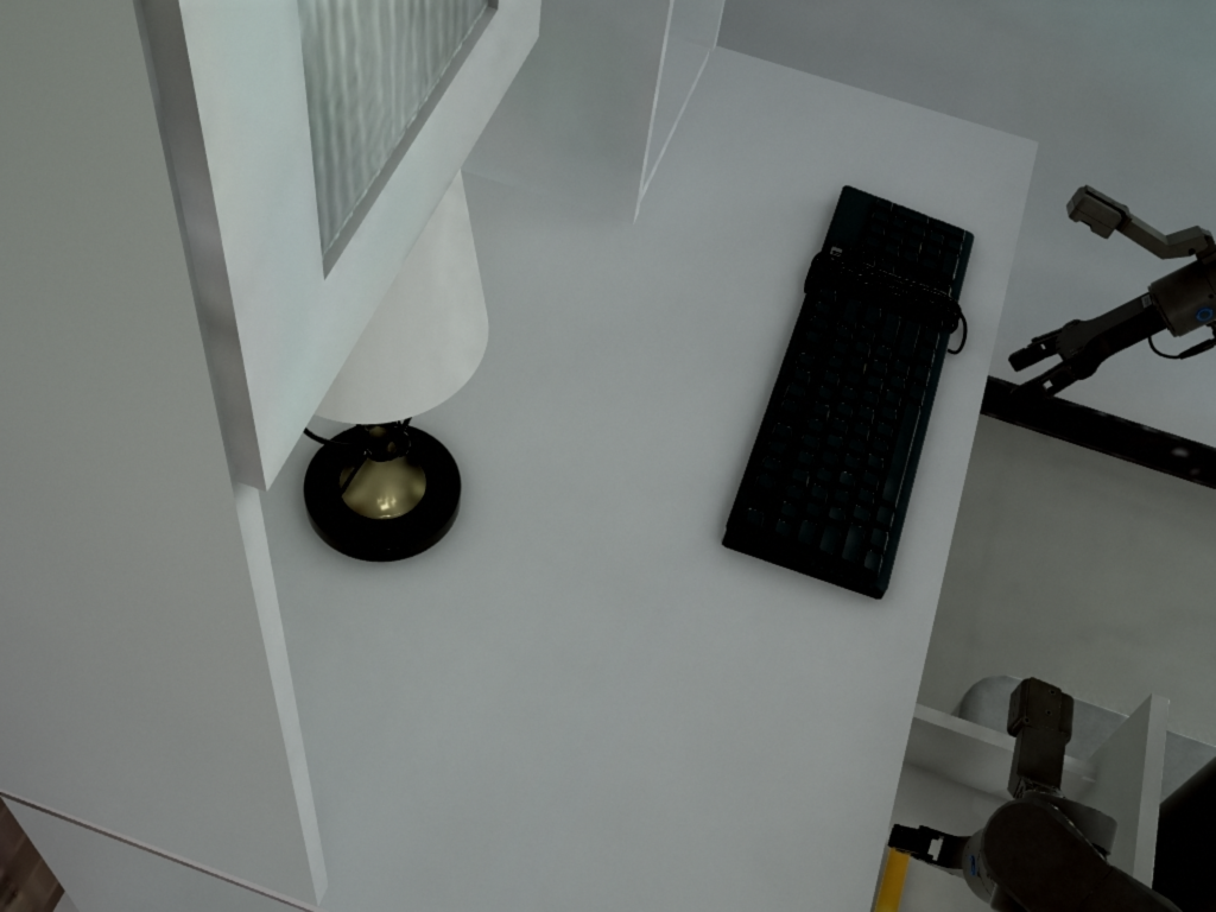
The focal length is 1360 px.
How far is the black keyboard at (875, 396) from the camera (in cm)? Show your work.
Real size ≈ 14.1 cm
Edges: (781, 366), (930, 414)
Size in the image = √((930 − 781)² + (414 − 366)²) = 157 px
Distance = focal length × real size ÷ size in the image = 1360 × 14.1 ÷ 157 = 122.1 cm
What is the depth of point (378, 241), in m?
0.55
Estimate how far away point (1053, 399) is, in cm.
216.6
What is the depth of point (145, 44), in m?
0.35
